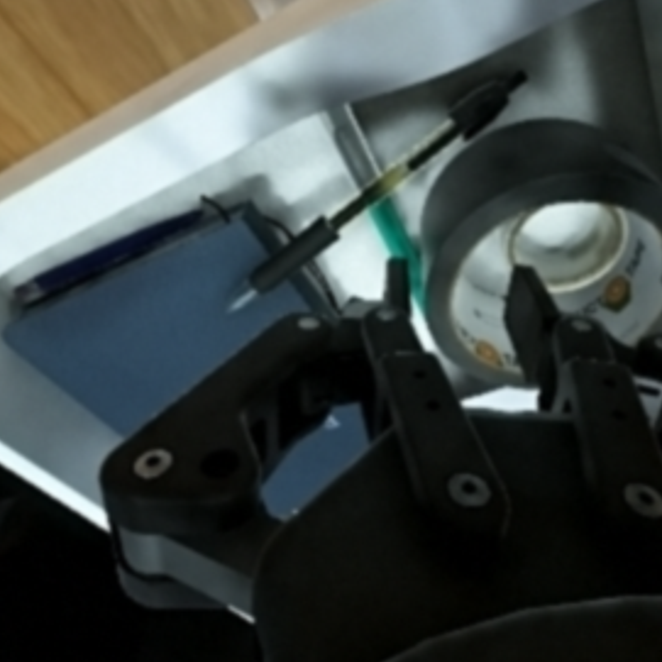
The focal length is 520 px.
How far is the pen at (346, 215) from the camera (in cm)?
19.3
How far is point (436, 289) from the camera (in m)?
0.183
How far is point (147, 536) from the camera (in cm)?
7.7
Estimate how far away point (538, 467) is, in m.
0.086
